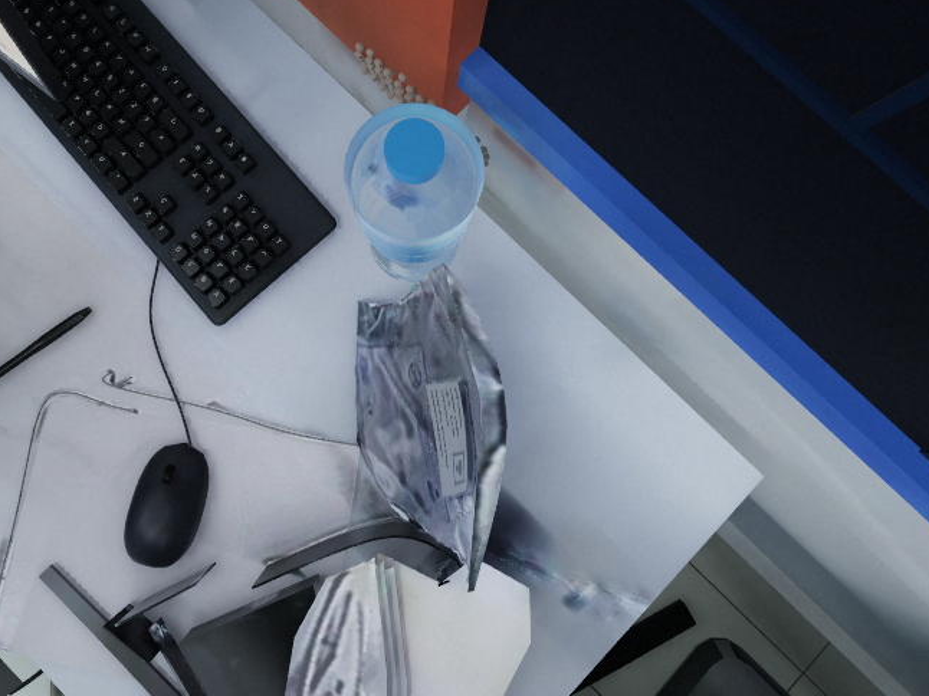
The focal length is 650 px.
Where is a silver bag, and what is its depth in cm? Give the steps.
Pixel: (452, 376)
Opposite edges: (425, 276), (436, 540)
Apparent span = √((436 - 425)² + (540 - 276)²) = 264 px
Real span ≈ 20.8 cm
Distance from the camera = focal length × real span / apparent span = 650 × 20.8 / 264 = 51.2 cm
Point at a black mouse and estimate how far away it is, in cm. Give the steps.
Pixel: (166, 539)
Opposite edges: (132, 494), (202, 515)
Apparent span = √((202 - 132)² + (515 - 494)²) = 73 px
Real span ≈ 6.2 cm
Distance from the camera = focal length × real span / apparent span = 650 × 6.2 / 73 = 55.2 cm
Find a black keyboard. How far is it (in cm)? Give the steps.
Pixel: (214, 233)
Opposite edges: (76, 161), (194, 60)
Apparent span = √((194 - 76)² + (161 - 60)²) = 155 px
Real span ≈ 14.6 cm
Distance from the camera = focal length × real span / apparent span = 650 × 14.6 / 155 = 61.2 cm
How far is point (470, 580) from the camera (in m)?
0.385
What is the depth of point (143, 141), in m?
0.603
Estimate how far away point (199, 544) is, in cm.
57.6
